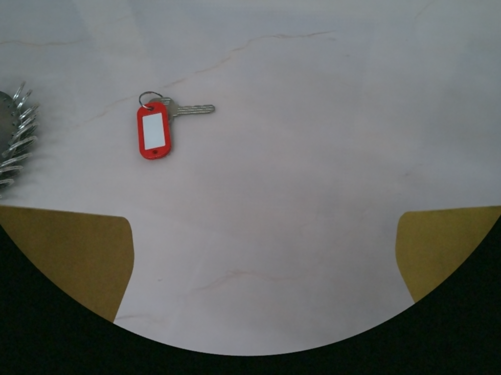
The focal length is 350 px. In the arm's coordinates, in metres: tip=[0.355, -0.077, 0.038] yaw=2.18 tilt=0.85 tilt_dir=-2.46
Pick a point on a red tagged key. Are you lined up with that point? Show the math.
Red tagged key: pixel (159, 127)
Spot straight below the gripper: (273, 323)
Gap right in the picture ~ -0.075 m
Gap up in the picture ~ 0.132 m
Picture right, in the arm's axes = (cos(yaw), sin(yaw)) = (cos(2.18), sin(2.18)) = (-0.572, 0.820)
Picture up, in the arm's axes = (-sin(yaw), cos(yaw)) = (-0.820, -0.572)
Move = gap right * picture right + gap up * picture up = -0.075 * (-0.572, 0.820) + 0.132 * (-0.820, -0.572) = (-0.065, -0.137) m
Target = tip + move = (0.355, -0.077) + (-0.065, -0.137) = (0.290, -0.214) m
Length of the move = sqrt((-0.065)**2 + (-0.137)**2) = 0.152 m
Lined up (within 0.02 m)? 0.152 >= 0.02, so no
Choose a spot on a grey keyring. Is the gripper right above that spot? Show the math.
Grey keyring: pixel (12, 141)
Spot straight below the gripper: (273, 323)
Gap right in the picture ~ -0.168 m
Gap up in the picture ~ 0.115 m
Picture right, in the arm's axes = (cos(yaw), sin(yaw)) = (cos(2.18), sin(2.18)) = (-0.572, 0.820)
Picture up, in the arm's axes = (-sin(yaw), cos(yaw)) = (-0.820, -0.572)
Move = gap right * picture right + gap up * picture up = -0.168 * (-0.572, 0.820) + 0.115 * (-0.820, -0.572) = (0.002, -0.204) m
Target = tip + move = (0.355, -0.077) + (0.002, -0.204) = (0.357, -0.281) m
Length of the move = sqrt(0.002**2 + (-0.204)**2) = 0.204 m
Lined up (within 0.02 m)? 0.204 >= 0.02, so no
